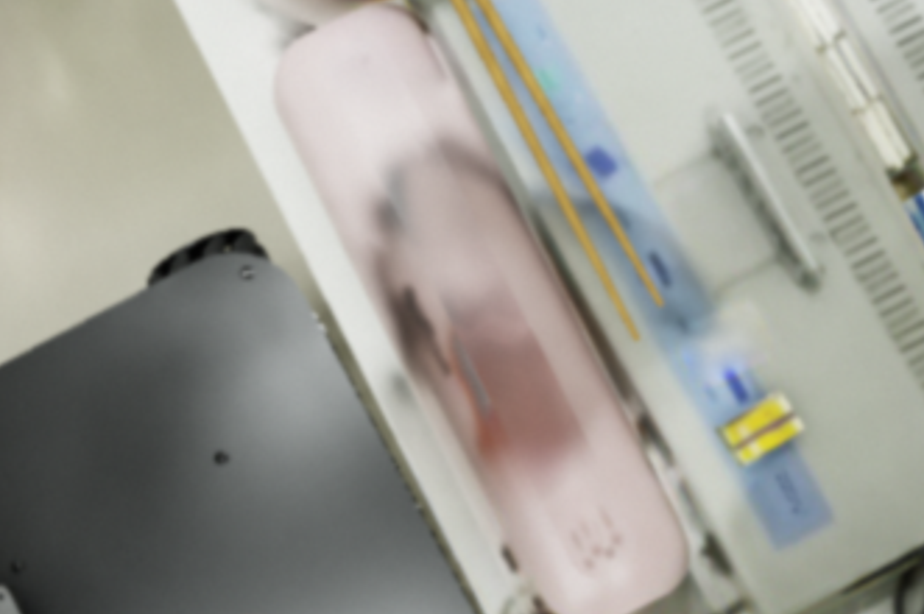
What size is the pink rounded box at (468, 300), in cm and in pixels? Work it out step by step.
Actual span ≈ 32.7 cm
Opposite edges: (330, 22), (625, 613)
Apparent span = √((625 - 330)² + (613 - 22)²) = 661 px
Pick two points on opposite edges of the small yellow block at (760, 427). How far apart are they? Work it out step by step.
Actual span ≈ 3.7 cm
Opposite edges: (728, 449), (790, 407)
Apparent span = √((790 - 728)² + (449 - 407)²) = 75 px
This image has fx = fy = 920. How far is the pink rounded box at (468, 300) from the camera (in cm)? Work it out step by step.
Depth = focal length × actual span / apparent span = 920 × 32.7 / 661 = 45.5 cm
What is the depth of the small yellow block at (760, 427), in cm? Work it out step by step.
Depth = focal length × actual span / apparent span = 920 × 3.7 / 75 = 45.4 cm
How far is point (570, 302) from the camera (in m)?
0.48
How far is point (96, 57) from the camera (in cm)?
124.0
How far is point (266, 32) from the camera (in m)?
0.53
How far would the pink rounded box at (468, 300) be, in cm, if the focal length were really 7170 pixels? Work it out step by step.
Depth = focal length × actual span / apparent span = 7170 × 32.7 / 661 = 354.7 cm
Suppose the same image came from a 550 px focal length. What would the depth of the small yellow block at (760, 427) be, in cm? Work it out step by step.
Depth = focal length × actual span / apparent span = 550 × 3.7 / 75 = 27.1 cm
